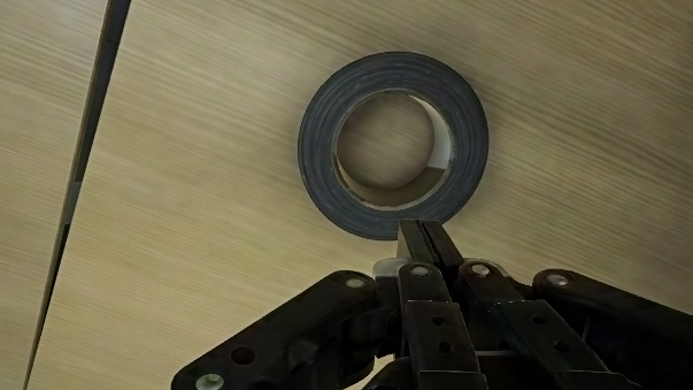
1. Looking at this frame, should the TCP go left to align with the dark tape roll at (345, 94)?
yes
2. how far ahead of the gripper tips is the dark tape roll at (345, 94) along its axis
about 0.159 m
3. Going 0.14 m along the direction the fingers point: short of the spot at pixel (47, 277) still?
yes
